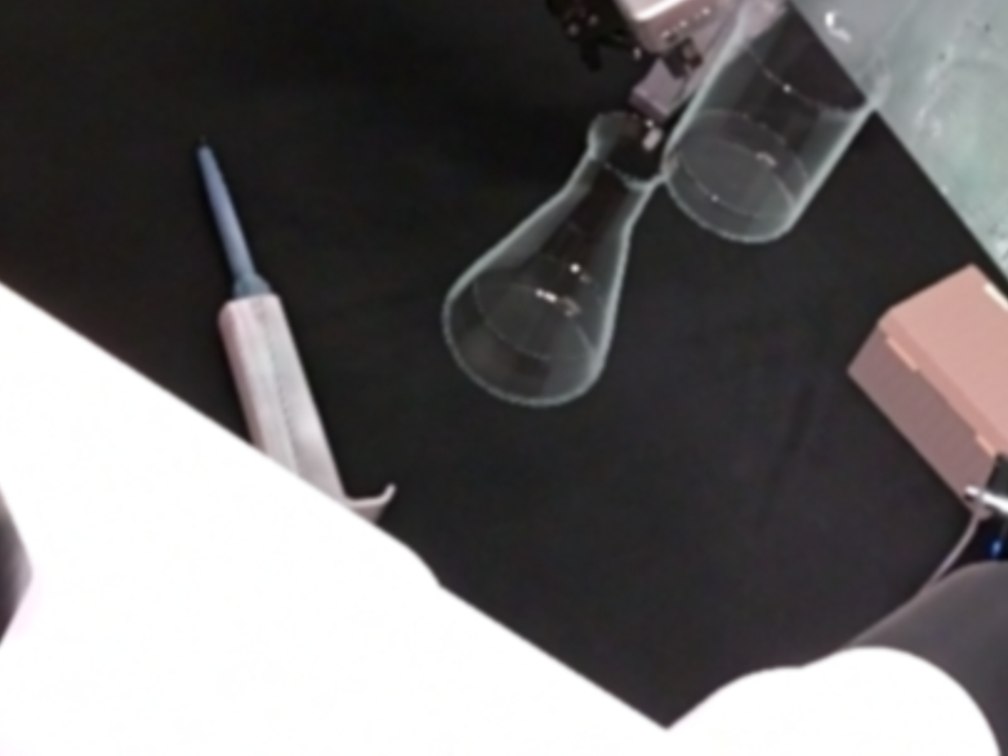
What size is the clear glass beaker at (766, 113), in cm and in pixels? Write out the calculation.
True size ≈ 14.5 cm
Opposite edges: (691, 216), (842, 13)
Size in pixels = sqrt((842 - 691)^2 + (216 - 13)^2) = 253 px
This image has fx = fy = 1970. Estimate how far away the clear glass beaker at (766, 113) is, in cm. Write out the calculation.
Distance from the camera = focal length * true size / size in pixels = 1970 * 14.5 / 253 = 112.9 cm
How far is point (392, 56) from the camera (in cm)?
110.7
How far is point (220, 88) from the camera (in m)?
1.029
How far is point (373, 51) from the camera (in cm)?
110.2
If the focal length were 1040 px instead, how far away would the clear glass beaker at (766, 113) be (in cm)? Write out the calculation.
Distance from the camera = focal length * true size / size in pixels = 1040 * 14.5 / 253 = 59.6 cm
